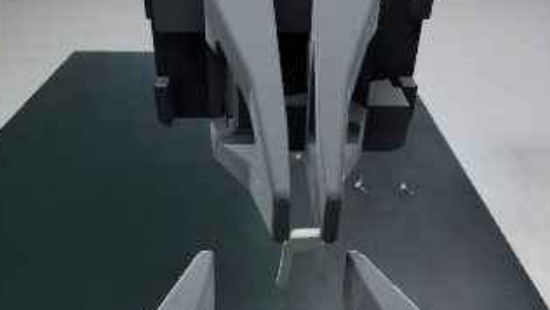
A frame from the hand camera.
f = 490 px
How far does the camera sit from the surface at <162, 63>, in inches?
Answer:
Approx. 7.4 in
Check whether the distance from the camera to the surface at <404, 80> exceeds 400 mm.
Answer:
No
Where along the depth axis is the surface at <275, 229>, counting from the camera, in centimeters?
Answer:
Approx. 10.8 cm
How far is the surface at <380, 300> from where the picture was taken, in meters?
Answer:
Approx. 0.095 m
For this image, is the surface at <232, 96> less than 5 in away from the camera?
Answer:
No
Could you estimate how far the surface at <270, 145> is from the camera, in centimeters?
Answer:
Approx. 10.9 cm
